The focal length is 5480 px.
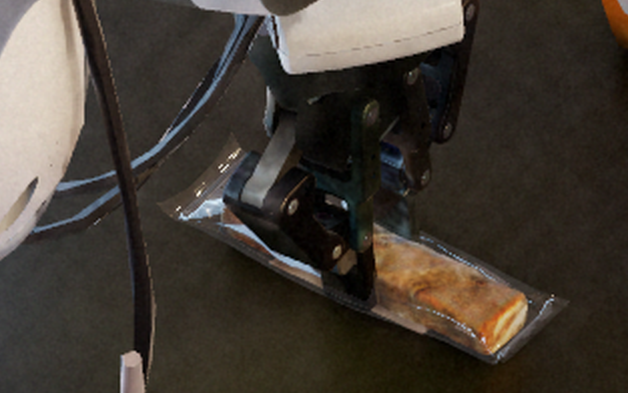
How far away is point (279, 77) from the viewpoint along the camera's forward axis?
194.5 centimetres

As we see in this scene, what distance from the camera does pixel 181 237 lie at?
6.833 ft

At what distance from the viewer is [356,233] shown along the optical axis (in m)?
2.003

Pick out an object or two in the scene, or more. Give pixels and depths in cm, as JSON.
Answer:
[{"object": "small brown wrapped snack", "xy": [456, 309], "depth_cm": 202.0}]

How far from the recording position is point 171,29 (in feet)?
7.103

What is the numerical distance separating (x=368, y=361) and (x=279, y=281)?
0.054 meters

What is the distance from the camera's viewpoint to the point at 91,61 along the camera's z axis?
4.589 ft

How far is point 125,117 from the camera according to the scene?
2.131 meters

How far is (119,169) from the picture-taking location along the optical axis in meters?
1.405

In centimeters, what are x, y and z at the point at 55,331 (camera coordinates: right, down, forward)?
(-9.7, 5.1, 205.1)

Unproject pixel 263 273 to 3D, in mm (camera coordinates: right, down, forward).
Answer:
(-19, 29, 2067)

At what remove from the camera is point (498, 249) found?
6.790ft
